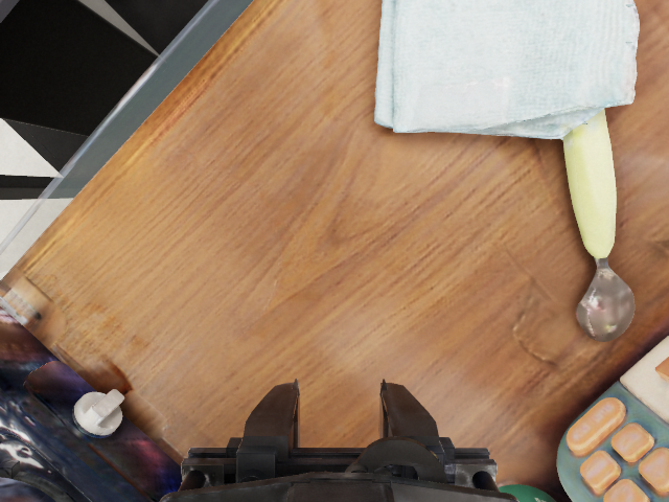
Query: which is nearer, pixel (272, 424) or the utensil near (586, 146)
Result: pixel (272, 424)
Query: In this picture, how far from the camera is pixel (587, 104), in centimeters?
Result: 22
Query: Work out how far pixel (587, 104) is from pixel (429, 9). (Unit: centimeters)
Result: 9
